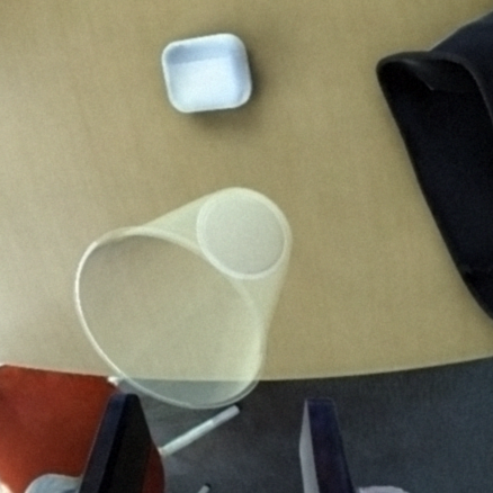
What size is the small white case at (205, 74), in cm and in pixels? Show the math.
Actual size ≈ 5.0 cm
Edges: (165, 81), (248, 67)
Size in pixels = √((248 - 165)² + (81 - 67)²) = 84 px
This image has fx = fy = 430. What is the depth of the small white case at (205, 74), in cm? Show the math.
Distance = focal length × actual size / size in pixels = 430 × 5.0 / 84 = 25.6 cm
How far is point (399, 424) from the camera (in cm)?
109.0
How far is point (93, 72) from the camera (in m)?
0.28
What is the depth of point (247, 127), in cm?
26.3
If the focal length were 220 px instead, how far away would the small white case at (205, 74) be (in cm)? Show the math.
Distance = focal length × actual size / size in pixels = 220 × 5.0 / 84 = 13.1 cm
